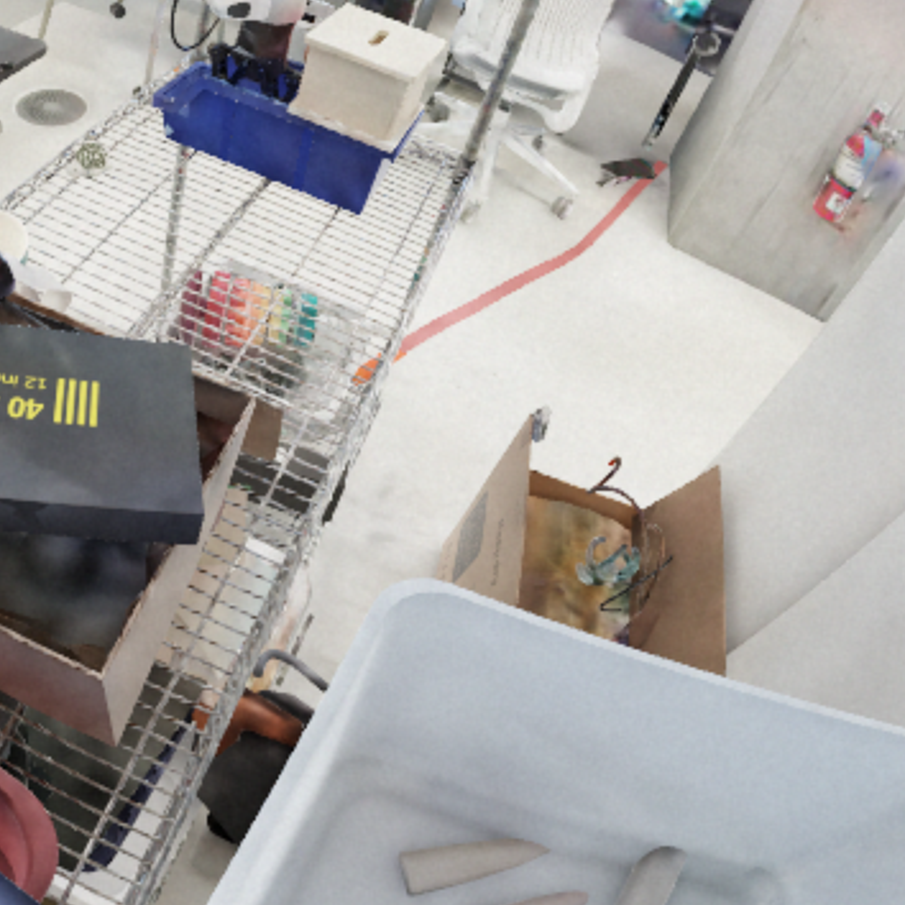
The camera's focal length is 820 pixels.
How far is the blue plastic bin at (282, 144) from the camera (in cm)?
117.5
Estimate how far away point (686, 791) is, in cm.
44.2
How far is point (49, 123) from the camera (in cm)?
228.6
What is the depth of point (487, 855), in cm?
48.6
